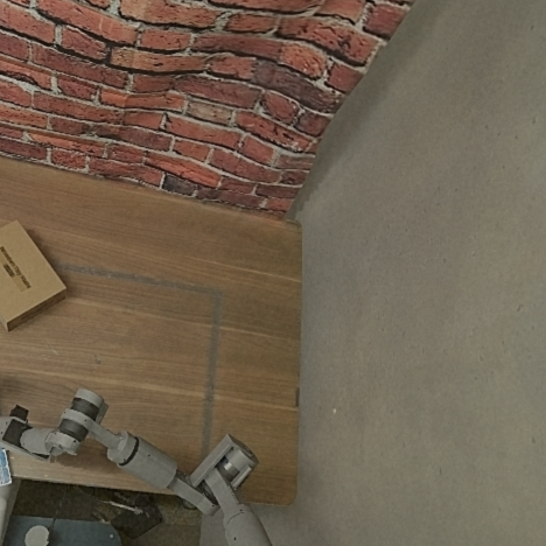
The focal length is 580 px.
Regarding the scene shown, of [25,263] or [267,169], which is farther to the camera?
[267,169]

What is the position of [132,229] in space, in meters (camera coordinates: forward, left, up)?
(1.469, 0.362, 0.113)

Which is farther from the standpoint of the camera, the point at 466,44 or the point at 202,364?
the point at 202,364

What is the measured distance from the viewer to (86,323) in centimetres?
133.6

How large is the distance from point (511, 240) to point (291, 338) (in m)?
0.749

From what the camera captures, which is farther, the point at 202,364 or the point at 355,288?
the point at 202,364

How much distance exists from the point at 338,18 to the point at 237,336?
76.7 centimetres

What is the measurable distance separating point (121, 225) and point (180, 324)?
0.980 ft

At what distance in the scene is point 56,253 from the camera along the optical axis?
4.513 ft

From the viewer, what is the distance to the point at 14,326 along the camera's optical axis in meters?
1.260

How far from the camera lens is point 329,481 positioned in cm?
123.3

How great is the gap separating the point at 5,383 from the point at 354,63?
98.8 centimetres

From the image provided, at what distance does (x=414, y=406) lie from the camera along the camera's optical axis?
997mm

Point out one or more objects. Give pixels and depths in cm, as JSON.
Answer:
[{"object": "brown cardboard box", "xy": [22, 268], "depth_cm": 126.4}]

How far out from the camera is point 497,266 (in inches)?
34.04

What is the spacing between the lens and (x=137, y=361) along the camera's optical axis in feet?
4.406

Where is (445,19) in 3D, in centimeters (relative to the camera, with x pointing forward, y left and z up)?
(112.1, -33.1, 48.9)

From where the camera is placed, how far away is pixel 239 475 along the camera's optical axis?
101.1cm
